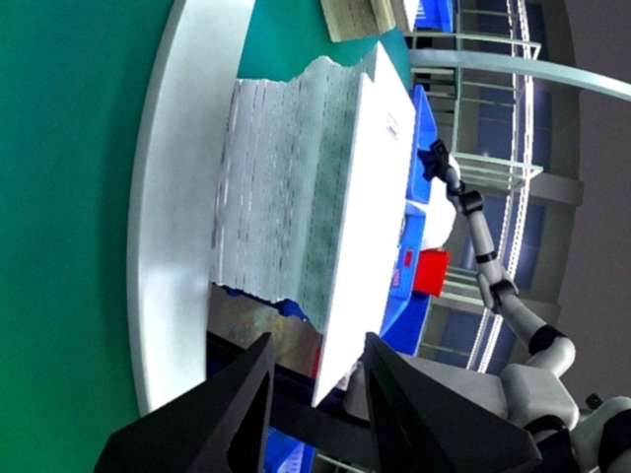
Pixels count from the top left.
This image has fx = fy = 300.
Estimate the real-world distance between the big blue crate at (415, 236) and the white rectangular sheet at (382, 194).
124.4 centimetres
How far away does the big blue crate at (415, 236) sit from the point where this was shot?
133.1 centimetres
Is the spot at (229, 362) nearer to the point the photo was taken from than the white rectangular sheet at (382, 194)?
no
